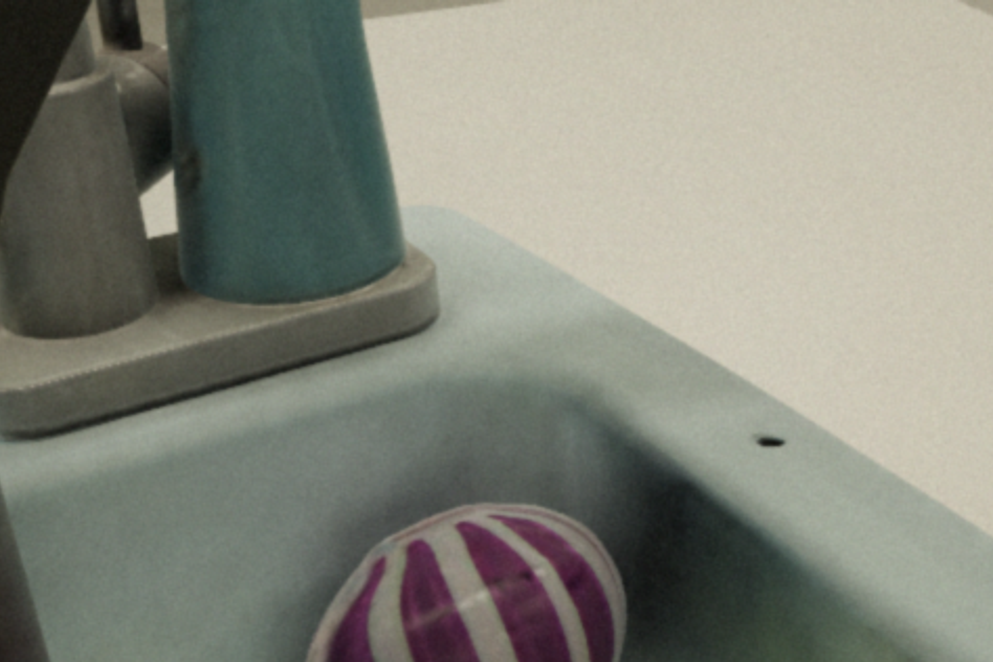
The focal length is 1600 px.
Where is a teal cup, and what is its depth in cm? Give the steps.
Pixel: (283, 68)
Endpoints: (172, 155), (387, 143)
Size in the image = √((387 - 172)² + (155 - 143)²) = 215 px
Actual size ≈ 3.8 cm
Distance = focal length · actual size / size in the image = 1600 · 3.8 / 215 = 28.3 cm
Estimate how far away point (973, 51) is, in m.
0.782
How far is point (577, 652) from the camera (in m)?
0.245
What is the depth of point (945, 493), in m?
0.426
